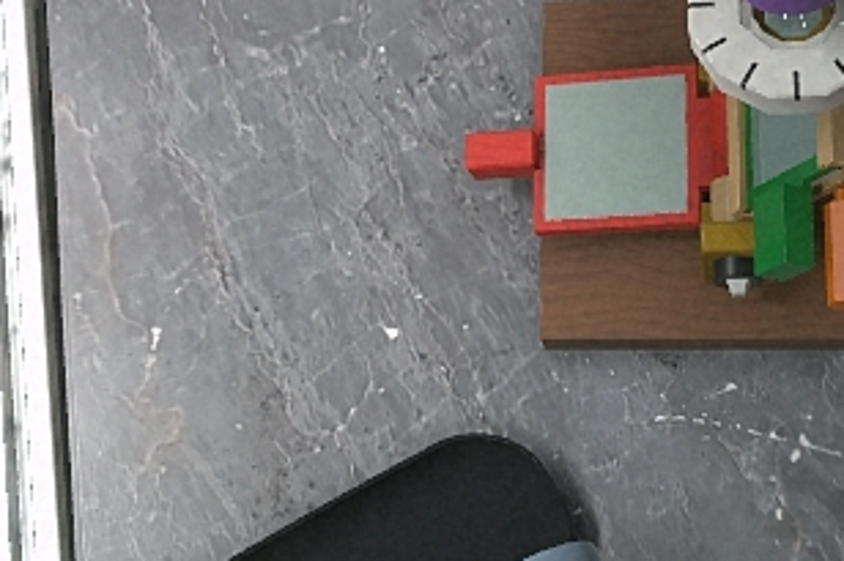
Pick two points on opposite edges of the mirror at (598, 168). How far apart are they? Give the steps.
Physical span: about 6.1 cm
Endpoints: (591, 71), (604, 232)
Apparent span = sqrt((604 - 591)^2 + (232 - 71)^2) = 162 px
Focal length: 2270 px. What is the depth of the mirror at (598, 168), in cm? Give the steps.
Distance = focal length * physical span / apparent span = 2270 * 6.1 / 162 = 85.5 cm
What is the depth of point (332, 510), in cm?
80.6
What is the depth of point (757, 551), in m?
0.780
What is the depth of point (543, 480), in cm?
79.4
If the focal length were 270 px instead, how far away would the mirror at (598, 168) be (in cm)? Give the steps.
Distance = focal length * physical span / apparent span = 270 * 6.1 / 162 = 10.2 cm
